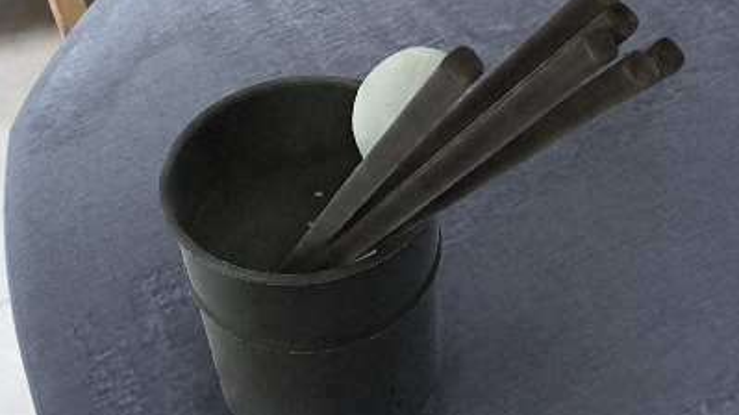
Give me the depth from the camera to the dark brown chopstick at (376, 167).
24.0 cm
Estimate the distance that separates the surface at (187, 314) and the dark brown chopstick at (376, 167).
20.9 cm
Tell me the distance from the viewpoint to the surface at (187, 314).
43.2 cm
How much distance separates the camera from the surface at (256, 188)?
39.2 cm
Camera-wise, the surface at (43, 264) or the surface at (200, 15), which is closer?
the surface at (43, 264)
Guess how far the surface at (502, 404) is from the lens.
39.7 cm
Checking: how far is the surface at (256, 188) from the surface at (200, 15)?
18.4 cm
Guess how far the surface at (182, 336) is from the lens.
42.5 cm
